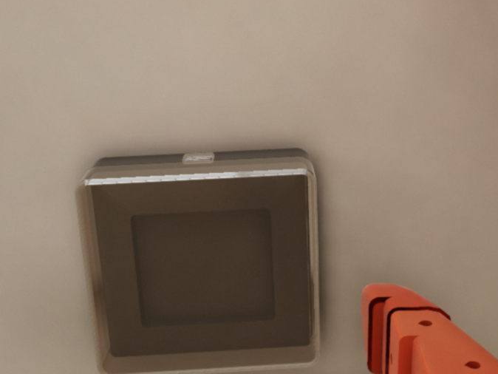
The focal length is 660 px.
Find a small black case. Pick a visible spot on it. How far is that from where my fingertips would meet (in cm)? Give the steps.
Where the fingertips would meet: pixel (275, 303), depth ~ 10.1 cm
Small black case: pixel (195, 238), depth ~ 12.5 cm
Ahead = object depth - fingertip depth = 12.5 - 10.1 = 2.4 cm
Right of the fingertips ~ -1.5 cm
Down from the fingertips ~ -0.7 cm
Distance = sqrt(ahead**2 + right**2 + down**2) = sqrt(2.4**2 + (-1.5)**2 + (-0.7)**2) = 2.9 cm
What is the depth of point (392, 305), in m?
0.09
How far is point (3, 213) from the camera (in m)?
0.14
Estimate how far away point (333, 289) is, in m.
0.15
